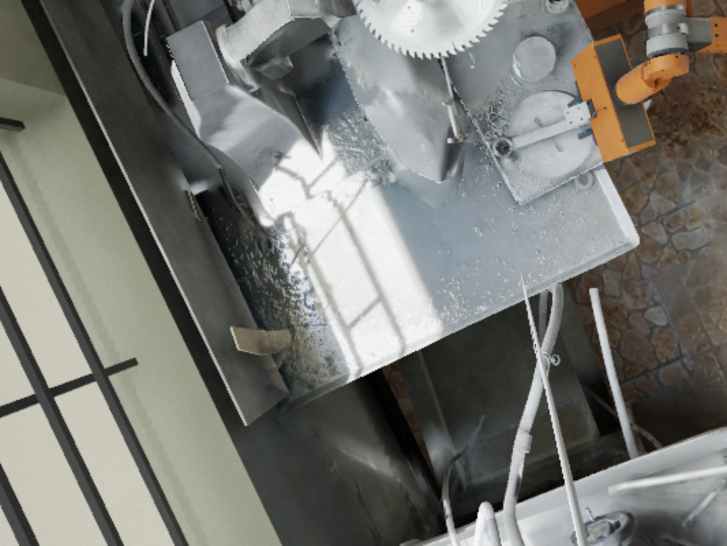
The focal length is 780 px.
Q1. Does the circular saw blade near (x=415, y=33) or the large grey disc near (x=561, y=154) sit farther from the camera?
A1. The large grey disc

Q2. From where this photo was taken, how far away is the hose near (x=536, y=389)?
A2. Approx. 1.01 m

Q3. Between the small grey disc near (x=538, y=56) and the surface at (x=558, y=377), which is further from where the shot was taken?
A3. The surface at (x=558, y=377)

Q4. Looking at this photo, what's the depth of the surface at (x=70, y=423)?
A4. Approx. 2.30 m

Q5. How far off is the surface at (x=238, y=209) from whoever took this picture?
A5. Approx. 1.34 m

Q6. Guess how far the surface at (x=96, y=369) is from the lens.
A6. Approx. 1.07 m

